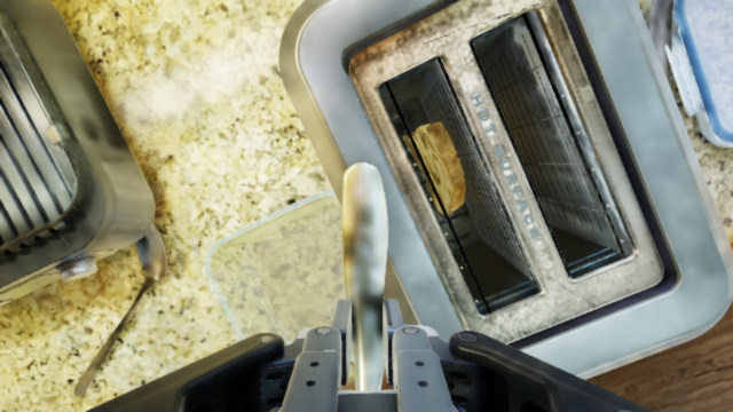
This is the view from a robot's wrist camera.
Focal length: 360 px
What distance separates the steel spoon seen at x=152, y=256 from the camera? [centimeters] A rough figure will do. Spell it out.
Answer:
Forty-two centimetres
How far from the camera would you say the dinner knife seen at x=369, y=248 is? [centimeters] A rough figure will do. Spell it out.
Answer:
Sixteen centimetres
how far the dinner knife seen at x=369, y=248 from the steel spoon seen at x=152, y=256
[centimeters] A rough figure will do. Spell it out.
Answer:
Thirty-six centimetres
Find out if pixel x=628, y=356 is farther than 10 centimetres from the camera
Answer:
Yes
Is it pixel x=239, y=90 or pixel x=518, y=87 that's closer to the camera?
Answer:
Pixel x=518, y=87
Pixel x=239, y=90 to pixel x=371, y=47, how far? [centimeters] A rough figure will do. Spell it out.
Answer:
Twenty-four centimetres
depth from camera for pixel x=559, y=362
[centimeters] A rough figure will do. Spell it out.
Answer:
Twenty centimetres
